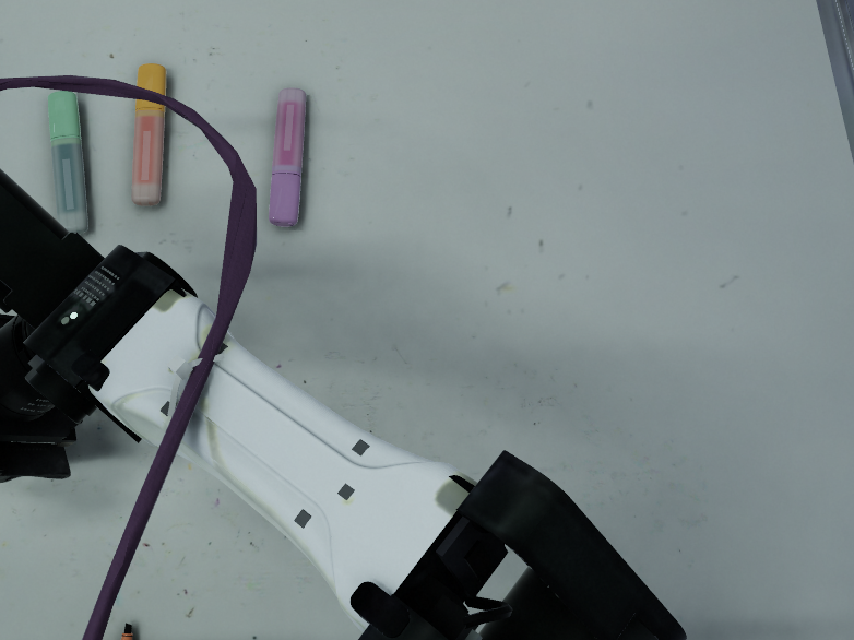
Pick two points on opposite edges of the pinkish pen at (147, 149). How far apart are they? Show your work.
True size ≈ 8.2 cm
Endpoints: (145, 206), (150, 108)
Size in the image = √((150 - 145)² + (206 - 108)²) = 98 px
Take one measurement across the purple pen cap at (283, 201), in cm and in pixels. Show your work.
True size ≈ 4.3 cm
Endpoints: (282, 227), (286, 173)
Size in the image = √((286 - 282)² + (227 - 173)²) = 54 px
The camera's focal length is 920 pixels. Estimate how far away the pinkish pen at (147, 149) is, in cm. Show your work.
Distance = focal length · true size / size in the image = 920 · 8.2 / 98 = 77.0 cm
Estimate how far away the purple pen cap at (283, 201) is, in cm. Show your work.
Distance = focal length · true size / size in the image = 920 · 4.3 / 54 = 73.3 cm
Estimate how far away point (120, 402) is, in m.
0.400
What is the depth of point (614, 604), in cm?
32.2
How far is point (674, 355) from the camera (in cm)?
71.4
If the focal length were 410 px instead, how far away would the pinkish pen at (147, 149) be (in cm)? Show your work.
Distance = focal length · true size / size in the image = 410 · 8.2 / 98 = 34.3 cm
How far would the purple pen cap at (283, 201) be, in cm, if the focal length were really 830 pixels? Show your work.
Distance = focal length · true size / size in the image = 830 · 4.3 / 54 = 66.1 cm
